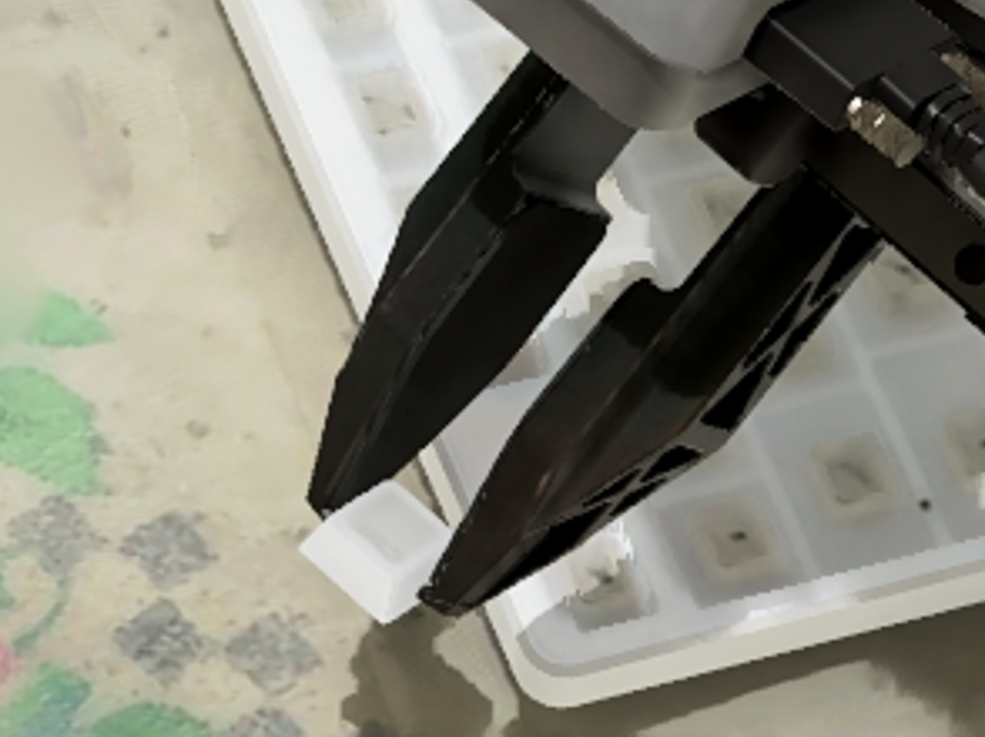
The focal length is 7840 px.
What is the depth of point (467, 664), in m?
1.068
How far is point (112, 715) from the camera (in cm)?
106.2
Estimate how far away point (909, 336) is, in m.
1.084
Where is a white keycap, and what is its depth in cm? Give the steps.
Position in the image: (400, 561)
Opposite edges: (345, 589), (425, 509)
Apparent size = √((425 - 345)² + (589 - 509)²) = 113 px
True size ≈ 1.5 cm
Depth = focal length · true size / apparent size = 7840 · 1.5 / 113 = 104.1 cm
